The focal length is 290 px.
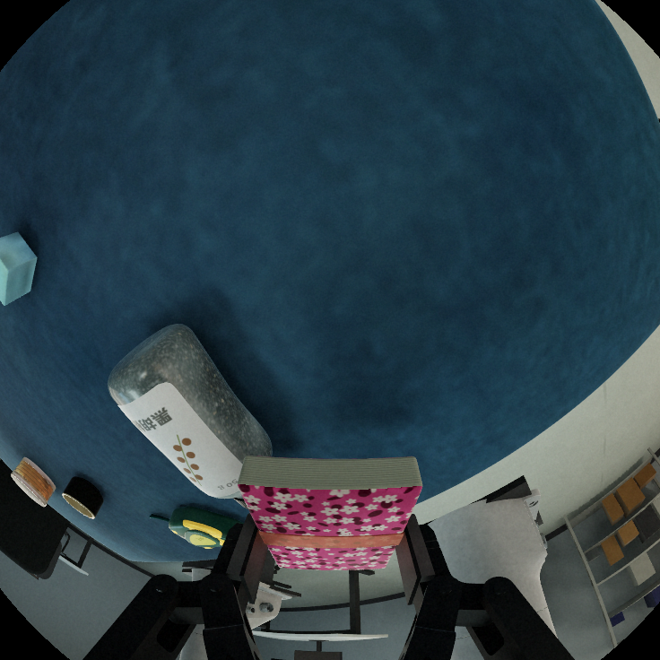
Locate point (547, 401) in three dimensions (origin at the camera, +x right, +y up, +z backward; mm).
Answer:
(172, -57, -182)

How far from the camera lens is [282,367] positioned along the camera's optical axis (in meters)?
0.169

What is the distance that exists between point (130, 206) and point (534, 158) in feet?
0.722

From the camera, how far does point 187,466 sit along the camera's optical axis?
0.428 feet

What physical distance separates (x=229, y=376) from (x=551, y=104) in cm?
25.3

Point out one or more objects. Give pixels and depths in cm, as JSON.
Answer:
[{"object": "grey bottle", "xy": [177, 400], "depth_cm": 11.9}, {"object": "pink patterned box", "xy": [327, 493], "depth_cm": 8.0}, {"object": "small round black container", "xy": [82, 494], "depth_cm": 24.4}, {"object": "light blue block", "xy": [11, 278], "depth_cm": 11.4}, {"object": "clear round plastic jar", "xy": [47, 490], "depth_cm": 28.7}]

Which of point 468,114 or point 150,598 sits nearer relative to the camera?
point 150,598

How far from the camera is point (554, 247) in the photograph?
0.130 m

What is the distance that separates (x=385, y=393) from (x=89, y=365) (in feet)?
0.739

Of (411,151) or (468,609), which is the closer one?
(468,609)

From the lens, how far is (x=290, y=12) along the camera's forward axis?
8.0 cm

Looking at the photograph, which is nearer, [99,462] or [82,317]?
[82,317]

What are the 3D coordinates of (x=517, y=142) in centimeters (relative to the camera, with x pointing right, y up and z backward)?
(9.6, 9.7, -10.6)

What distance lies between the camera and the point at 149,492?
0.839 ft

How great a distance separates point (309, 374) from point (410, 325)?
2.53 inches

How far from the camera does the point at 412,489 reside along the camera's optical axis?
0.260ft

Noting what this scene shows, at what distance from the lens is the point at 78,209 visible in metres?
0.123

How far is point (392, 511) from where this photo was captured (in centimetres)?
8.6
